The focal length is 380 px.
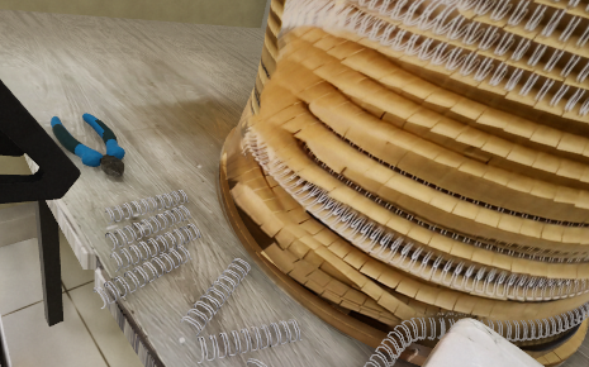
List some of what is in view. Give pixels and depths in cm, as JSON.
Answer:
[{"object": "blue handled pliers", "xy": [114, 155], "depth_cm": 42.4}]

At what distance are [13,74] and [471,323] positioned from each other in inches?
25.43

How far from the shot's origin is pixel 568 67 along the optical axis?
0.692 ft

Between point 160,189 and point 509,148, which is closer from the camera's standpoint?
point 509,148

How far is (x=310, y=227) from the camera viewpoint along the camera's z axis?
33.7 cm

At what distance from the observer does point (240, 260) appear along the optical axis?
37.0 centimetres

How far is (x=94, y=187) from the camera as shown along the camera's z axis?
15.53 inches

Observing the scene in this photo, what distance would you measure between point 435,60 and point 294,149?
0.15m

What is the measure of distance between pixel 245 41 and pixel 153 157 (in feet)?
2.15

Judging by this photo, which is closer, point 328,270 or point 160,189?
point 328,270

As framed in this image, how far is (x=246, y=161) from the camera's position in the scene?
404mm

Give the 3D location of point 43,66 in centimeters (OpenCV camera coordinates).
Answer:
(-39.1, -18.3, 57.8)

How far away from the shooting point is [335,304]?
1.104ft

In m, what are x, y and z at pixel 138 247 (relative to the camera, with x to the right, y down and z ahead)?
(-0.143, 0.058, 0.348)

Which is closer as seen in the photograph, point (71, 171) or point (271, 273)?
point (71, 171)

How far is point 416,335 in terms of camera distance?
1.075 feet

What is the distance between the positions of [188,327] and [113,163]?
207 mm

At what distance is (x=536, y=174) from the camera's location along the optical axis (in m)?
0.25
